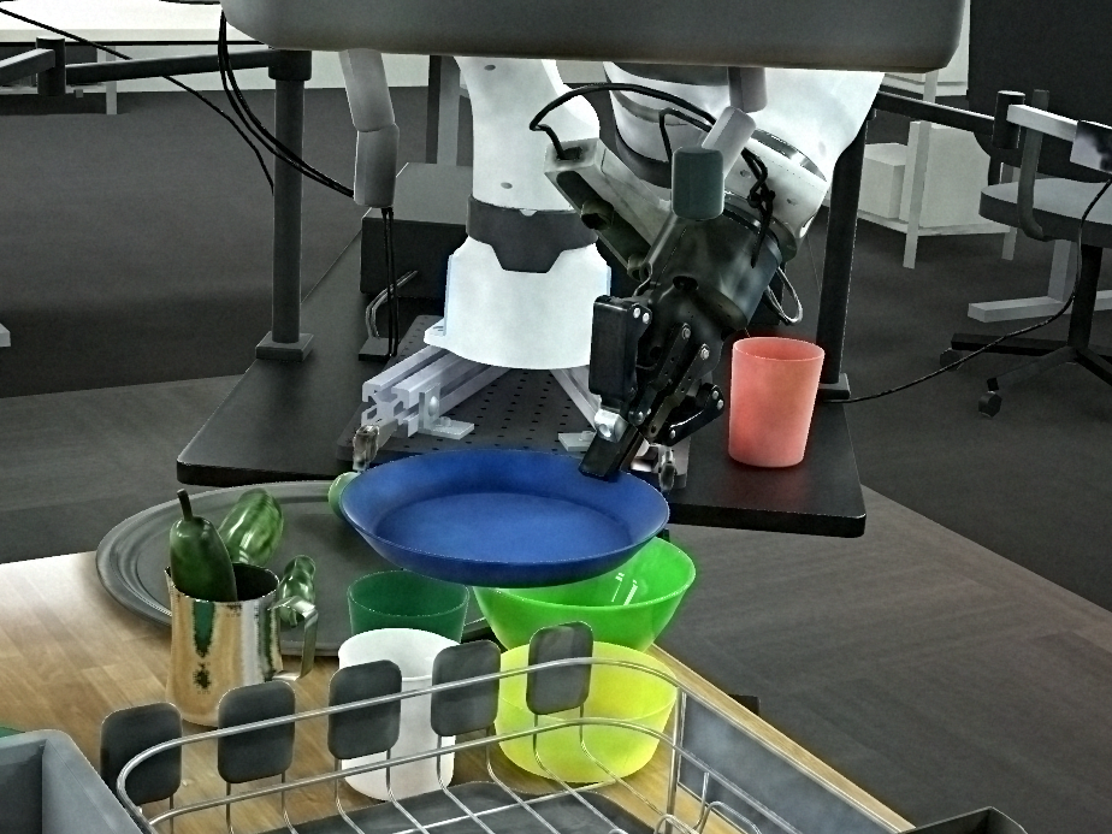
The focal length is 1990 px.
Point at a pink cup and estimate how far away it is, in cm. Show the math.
Pixel: (759, 420)
Edge pixels: (730, 399), (813, 405)
Apparent size = sqrt((813 - 730)^2 + (405 - 399)^2) = 83 px
Real size ≈ 7.4 cm
Distance from the camera = focal length * real size / apparent size = 1990 * 7.4 / 83 = 177.4 cm
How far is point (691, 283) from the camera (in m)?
1.198
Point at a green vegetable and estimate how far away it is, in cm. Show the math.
Pixel: (200, 580)
Edge pixels: (169, 550), (223, 543)
Apparent size = sqrt((223 - 169)^2 + (550 - 543)^2) = 54 px
Real size ≈ 3.3 cm
Distance from the camera = focal length * real size / apparent size = 1990 * 3.3 / 54 = 121.6 cm
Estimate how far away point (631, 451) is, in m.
1.195
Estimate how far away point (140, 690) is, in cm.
129.1
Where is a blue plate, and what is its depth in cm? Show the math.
Pixel: (506, 514)
Edge pixels: (345, 518), (668, 518)
Apparent size = 668 - 345 = 323 px
Real size ≈ 18.2 cm
Distance from the camera = focal length * real size / apparent size = 1990 * 18.2 / 323 = 112.1 cm
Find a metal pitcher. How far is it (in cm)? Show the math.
Pixel: (237, 630)
Edge pixels: (172, 644), (315, 643)
Apparent size = sqrt((315 - 172)^2 + (644 - 643)^2) = 143 px
Real size ≈ 9.0 cm
Distance from the camera = focal length * real size / apparent size = 1990 * 9.0 / 143 = 125.2 cm
